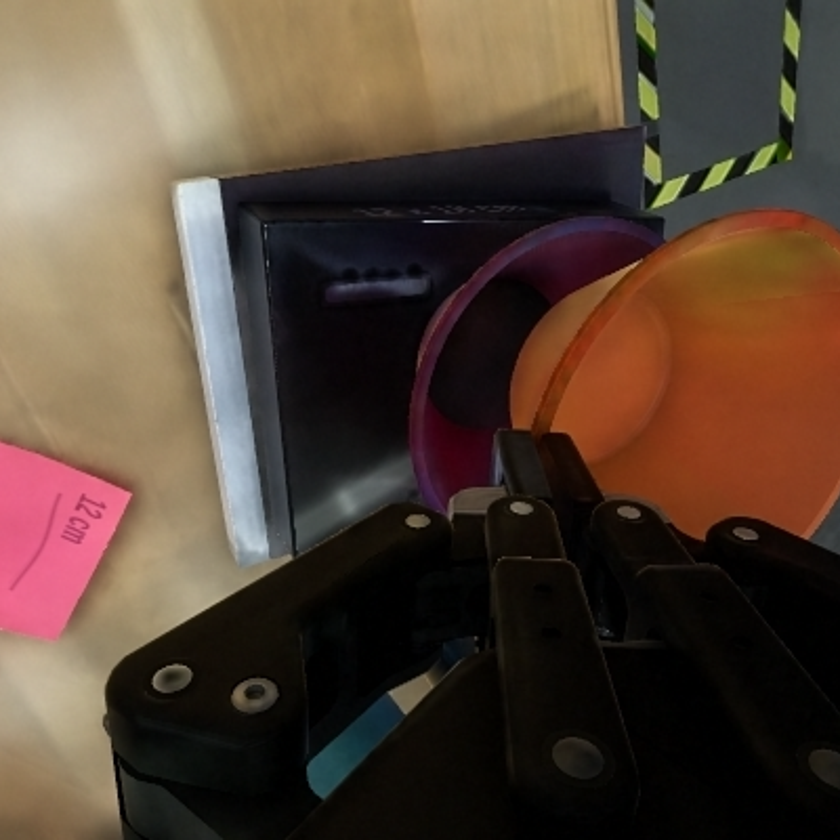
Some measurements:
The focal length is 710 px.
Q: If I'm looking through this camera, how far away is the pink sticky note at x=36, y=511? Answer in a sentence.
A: The distance between the lens and the pink sticky note at x=36, y=511 is 27.3 centimeters.
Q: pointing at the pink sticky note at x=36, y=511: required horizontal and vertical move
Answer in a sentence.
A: Aligning the claw with the pink sticky note at x=36, y=511 in the gripper's own frame takes 17.2 centimeters left and 6.1 centimeters down.
